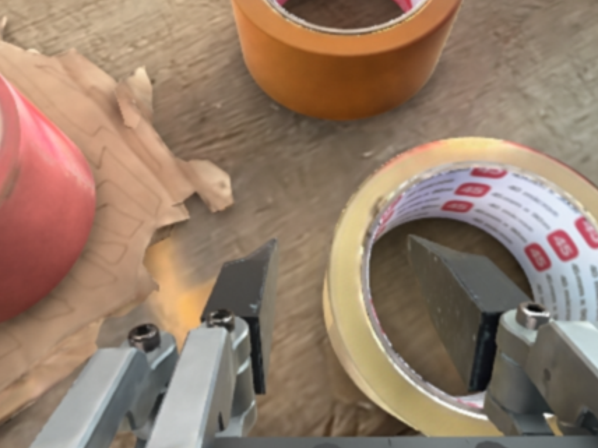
1. With depth held fixed, what translation aligns the gripper with the red tape roll at (28, 163)? Use cm. Roughly is fine. Answer in JSON. Use signs: + is right and up.
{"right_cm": -11, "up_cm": 3}
2. how far r the fingers from the surface at (383, 27)
Use cm. Roughly is fine. Answer in JSON.
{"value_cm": 9}
